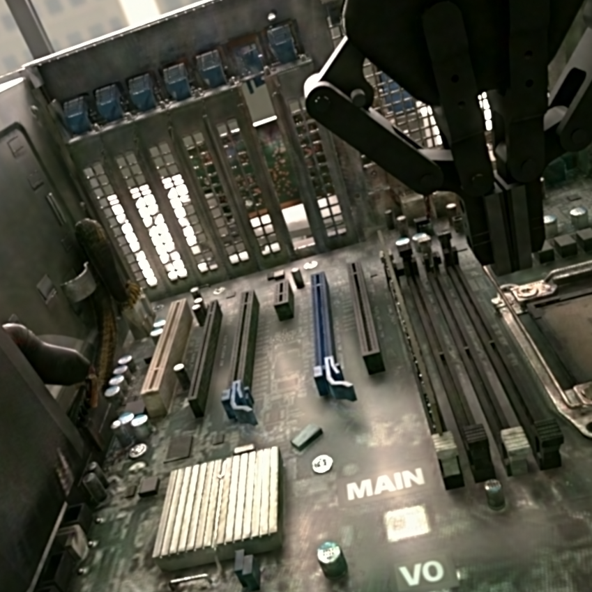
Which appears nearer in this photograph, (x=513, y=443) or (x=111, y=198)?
(x=513, y=443)

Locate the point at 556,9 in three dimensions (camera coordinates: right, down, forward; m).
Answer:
(0.083, -0.092, 0.200)

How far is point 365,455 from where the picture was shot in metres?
0.22

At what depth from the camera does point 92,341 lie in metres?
0.32

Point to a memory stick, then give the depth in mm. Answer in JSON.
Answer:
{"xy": [438, 421], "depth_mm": 188}

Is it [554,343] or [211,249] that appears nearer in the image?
[554,343]

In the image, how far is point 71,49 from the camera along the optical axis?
0.32 metres

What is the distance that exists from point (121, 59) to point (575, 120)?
241mm

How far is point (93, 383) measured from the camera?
248 mm

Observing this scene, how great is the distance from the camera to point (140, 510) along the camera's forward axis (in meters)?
0.23

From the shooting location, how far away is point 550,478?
18.9cm

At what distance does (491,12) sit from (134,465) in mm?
216

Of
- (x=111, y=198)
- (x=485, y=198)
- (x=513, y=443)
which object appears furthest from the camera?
(x=111, y=198)

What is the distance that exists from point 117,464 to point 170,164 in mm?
174

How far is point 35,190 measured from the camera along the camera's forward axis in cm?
30.9

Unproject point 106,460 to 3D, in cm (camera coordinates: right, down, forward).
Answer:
(-8.3, 7.2, 26.4)

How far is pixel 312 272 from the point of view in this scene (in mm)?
359

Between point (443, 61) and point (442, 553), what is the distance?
0.504ft
